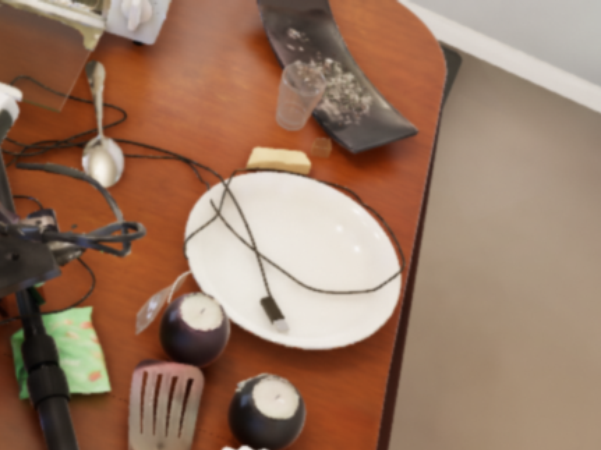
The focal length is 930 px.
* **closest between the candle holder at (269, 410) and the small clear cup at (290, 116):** the candle holder
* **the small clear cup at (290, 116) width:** 0.04 metres
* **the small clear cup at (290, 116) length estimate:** 0.08 metres
